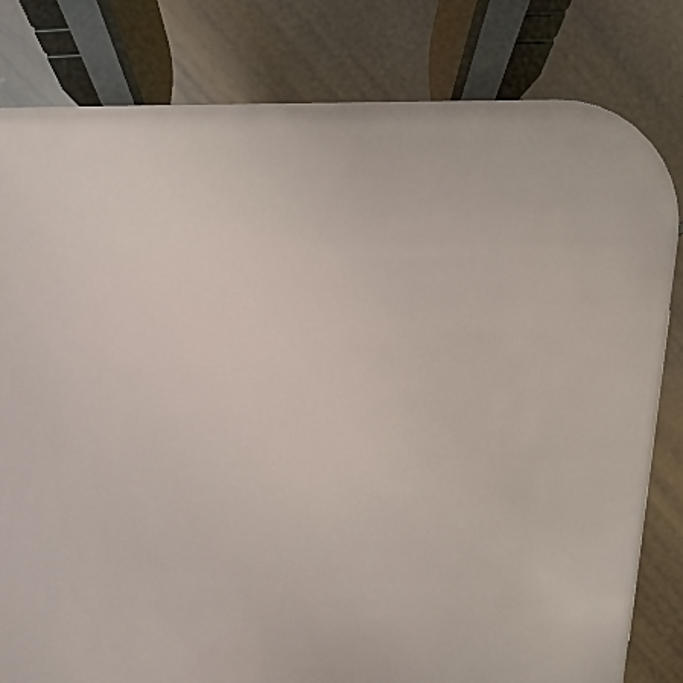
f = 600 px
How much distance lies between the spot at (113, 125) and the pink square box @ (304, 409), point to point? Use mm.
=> 40
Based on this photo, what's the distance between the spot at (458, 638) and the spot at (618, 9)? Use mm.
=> 222
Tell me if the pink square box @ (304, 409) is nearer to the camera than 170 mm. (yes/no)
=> yes
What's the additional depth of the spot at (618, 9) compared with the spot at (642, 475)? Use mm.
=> 144
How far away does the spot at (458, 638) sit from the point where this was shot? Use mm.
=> 80
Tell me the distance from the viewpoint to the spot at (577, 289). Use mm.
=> 76
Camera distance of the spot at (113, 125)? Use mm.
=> 70
